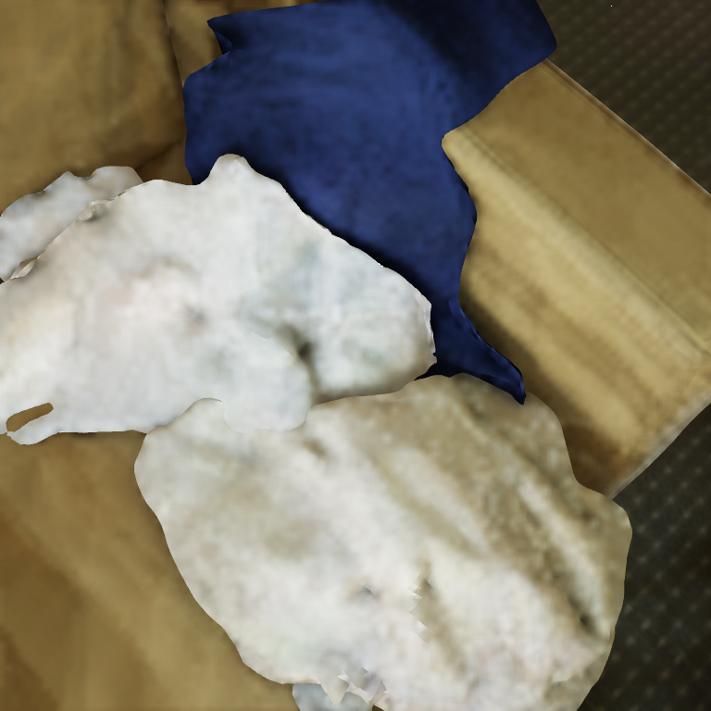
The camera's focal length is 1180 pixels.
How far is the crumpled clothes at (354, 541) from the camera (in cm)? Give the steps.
True size ≈ 32.3 cm
Endpoints: (166, 541), (630, 541)
Size in pixels = 630 - 166 = 464 px
Distance from the camera = focal length × true size / size in pixels = 1180 × 32.3 / 464 = 82.1 cm
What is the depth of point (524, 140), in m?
0.770
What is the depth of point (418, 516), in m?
0.752
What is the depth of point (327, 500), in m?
0.777
